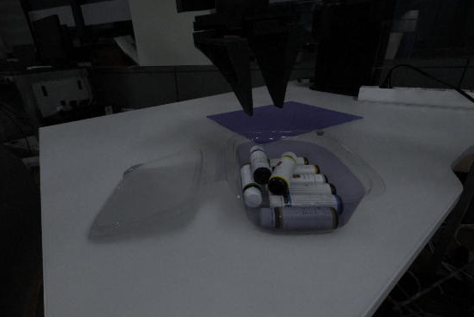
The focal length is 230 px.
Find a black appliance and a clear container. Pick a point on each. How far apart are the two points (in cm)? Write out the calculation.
Black appliance: pixel (346, 39), depth ≈ 82.8 cm
Clear container: pixel (168, 177), depth ≈ 30.8 cm
Gap in the image plane ≈ 68.4 cm
Depth gap = 82.8 - 30.8 = 52.0 cm
Straight-line distance = sqrt(gap in the image plane^2 + depth gap^2) = sqrt(68.4^2 + 52.0^2) = 85.9 cm
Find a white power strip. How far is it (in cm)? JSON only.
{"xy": [412, 94], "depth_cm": 69.2}
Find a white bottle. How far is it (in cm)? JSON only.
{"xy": [258, 164], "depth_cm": 30.7}
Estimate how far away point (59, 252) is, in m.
0.247
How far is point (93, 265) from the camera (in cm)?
23.0
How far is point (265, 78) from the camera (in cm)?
28.3
